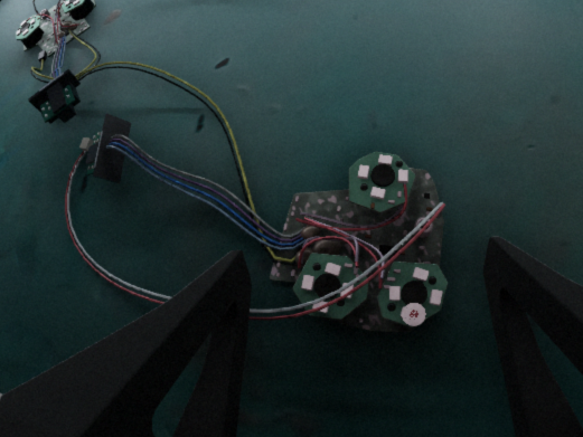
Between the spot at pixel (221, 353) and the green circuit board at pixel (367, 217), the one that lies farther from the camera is the green circuit board at pixel (367, 217).
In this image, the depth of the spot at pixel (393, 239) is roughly 127 millimetres.
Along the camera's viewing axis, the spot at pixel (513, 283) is 84 millimetres out.
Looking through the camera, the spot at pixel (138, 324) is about 73 millimetres away.
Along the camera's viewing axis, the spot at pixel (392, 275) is 114 millimetres out.
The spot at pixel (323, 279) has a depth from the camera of 116 millimetres.
